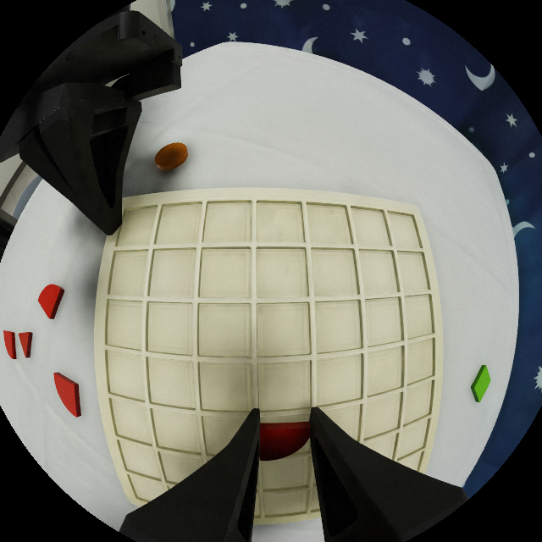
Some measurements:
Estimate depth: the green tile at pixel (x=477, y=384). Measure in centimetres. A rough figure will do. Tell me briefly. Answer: I'd say 9 centimetres.
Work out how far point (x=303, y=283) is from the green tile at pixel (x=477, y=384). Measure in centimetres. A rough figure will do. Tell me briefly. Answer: Best guess: 18 centimetres.
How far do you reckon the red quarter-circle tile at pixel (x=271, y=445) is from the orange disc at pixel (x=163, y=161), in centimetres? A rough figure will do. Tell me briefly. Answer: Around 19 centimetres.
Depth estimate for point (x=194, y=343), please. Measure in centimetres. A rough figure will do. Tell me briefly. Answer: About 9 centimetres from the camera.
